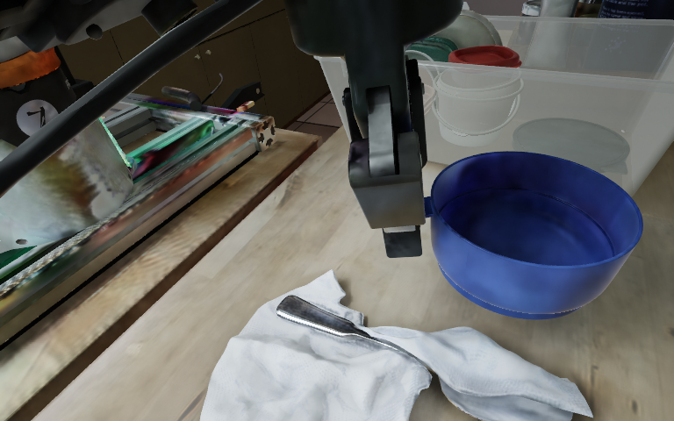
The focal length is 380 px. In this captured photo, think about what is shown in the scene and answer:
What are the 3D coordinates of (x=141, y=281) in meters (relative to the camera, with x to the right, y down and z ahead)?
(-0.198, 0.071, 0.387)

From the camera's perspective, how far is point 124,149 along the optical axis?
24.67 inches

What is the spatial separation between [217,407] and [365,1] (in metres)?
0.219

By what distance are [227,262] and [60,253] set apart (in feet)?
0.556

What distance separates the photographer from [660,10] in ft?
1.357

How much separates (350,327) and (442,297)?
74 mm

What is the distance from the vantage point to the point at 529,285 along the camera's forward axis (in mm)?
186

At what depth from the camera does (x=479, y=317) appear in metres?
0.262

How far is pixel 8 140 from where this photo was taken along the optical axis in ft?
1.066

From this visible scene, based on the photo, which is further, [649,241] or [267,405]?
[649,241]

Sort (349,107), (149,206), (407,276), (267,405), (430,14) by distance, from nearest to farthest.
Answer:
(430,14)
(349,107)
(267,405)
(407,276)
(149,206)

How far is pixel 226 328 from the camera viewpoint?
0.272m

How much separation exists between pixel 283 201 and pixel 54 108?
0.222 meters

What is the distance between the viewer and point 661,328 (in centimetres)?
24.5

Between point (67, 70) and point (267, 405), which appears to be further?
point (67, 70)

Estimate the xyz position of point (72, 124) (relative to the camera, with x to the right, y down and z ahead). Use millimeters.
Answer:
(-46, -15, 67)

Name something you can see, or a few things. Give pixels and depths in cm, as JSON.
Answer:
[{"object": "white napkin", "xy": [247, 375], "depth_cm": 23.3}, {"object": "blue bowl", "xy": [509, 216], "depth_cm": 27.1}]

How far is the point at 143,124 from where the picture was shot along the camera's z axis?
647mm
